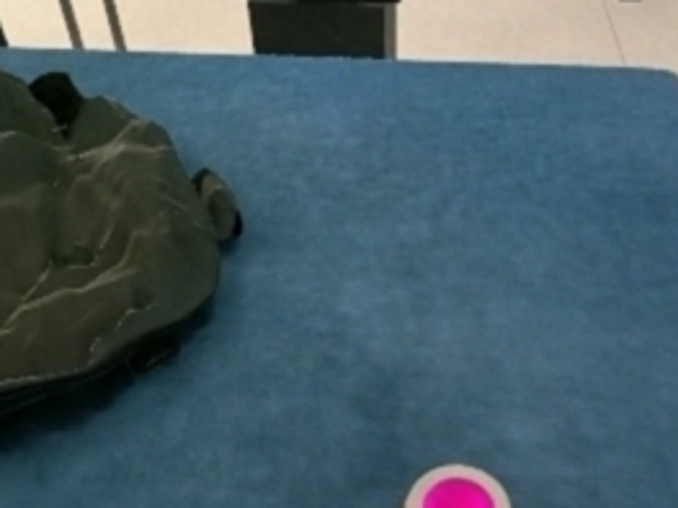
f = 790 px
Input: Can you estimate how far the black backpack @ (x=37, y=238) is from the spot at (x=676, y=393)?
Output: 39.2 cm.
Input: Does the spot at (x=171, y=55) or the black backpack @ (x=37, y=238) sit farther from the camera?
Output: The spot at (x=171, y=55).
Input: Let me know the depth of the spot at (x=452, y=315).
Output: 47.3 cm.
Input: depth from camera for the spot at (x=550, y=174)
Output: 57.7 cm.
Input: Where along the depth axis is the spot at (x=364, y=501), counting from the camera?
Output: 38.1 cm.
